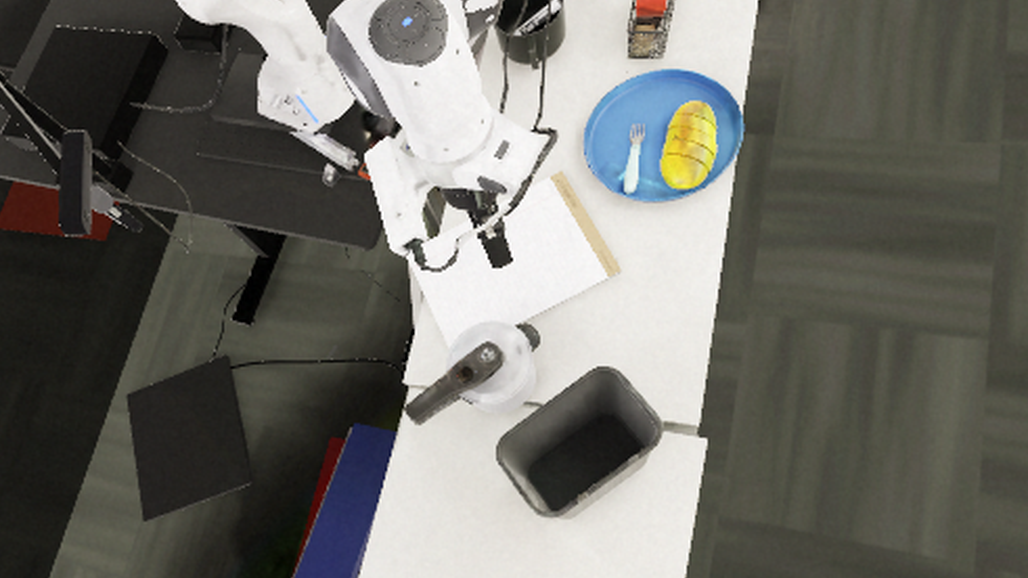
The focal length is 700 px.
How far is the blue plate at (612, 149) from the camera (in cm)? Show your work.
Real size ~ 24.9 cm
Endpoints: (584, 136), (743, 136)
Apparent size = 743 - 584 = 159 px
Depth = focal length * real size / apparent size = 700 * 24.9 / 159 = 109.6 cm
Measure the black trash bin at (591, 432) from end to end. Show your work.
Real size ~ 19.6 cm
Endpoints: (518, 492), (643, 398)
Apparent size = sqrt((643 - 518)**2 + (492 - 398)**2) = 156 px
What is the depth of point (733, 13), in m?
1.189
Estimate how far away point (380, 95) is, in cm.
65.6
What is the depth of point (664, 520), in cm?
98.8
